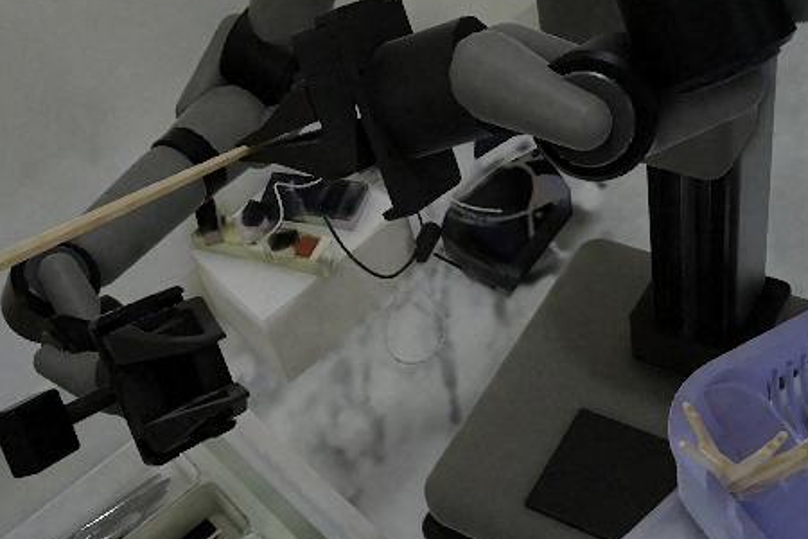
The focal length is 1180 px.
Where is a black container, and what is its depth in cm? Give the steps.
Pixel: (532, 214)
Opposite edges: (476, 186), (543, 253)
Span in pixels = sqrt((543 - 476)^2 + (253 - 186)^2) = 95 px
Physical span: about 15.8 cm
Depth = focal length * physical span / span in pixels = 1180 * 15.8 / 95 = 196.3 cm
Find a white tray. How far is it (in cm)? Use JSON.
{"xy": [200, 511], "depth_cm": 118.8}
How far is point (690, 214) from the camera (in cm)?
121.9
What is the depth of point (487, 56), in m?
0.512
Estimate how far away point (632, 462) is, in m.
1.361
